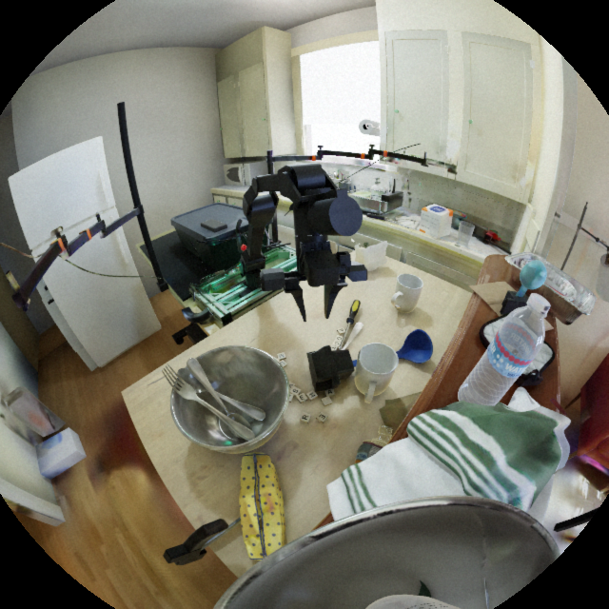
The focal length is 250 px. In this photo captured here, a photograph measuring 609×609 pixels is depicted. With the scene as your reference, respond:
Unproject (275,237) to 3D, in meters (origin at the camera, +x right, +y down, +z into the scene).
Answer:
(-0.145, -0.334, 1.194)

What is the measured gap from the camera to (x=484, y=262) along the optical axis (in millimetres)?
682

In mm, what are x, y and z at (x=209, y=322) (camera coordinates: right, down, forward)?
(-324, 60, 802)

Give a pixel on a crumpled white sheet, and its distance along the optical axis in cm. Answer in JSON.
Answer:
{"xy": [379, 258], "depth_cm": 88.3}

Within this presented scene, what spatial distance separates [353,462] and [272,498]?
0.164 m

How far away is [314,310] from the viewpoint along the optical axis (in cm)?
73.7

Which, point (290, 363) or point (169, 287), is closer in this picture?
point (290, 363)

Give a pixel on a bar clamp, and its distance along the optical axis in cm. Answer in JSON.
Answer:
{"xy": [206, 538], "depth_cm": 20.1}

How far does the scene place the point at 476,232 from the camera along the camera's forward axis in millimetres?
1279

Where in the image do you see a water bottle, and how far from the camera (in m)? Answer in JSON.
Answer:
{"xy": [490, 389], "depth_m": 0.242}

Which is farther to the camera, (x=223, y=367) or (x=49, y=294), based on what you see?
(x=49, y=294)

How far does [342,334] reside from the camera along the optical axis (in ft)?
2.151

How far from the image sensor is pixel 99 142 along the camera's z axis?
934 millimetres

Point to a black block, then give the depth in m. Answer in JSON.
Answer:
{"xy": [332, 361], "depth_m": 0.511}

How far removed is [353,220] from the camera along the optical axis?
1.062 ft

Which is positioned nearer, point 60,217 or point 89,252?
point 60,217

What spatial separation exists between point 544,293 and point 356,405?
611mm

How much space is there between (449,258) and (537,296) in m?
1.127

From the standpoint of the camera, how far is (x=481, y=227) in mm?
1244

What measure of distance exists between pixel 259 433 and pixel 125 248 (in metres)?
1.692

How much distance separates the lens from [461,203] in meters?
1.340
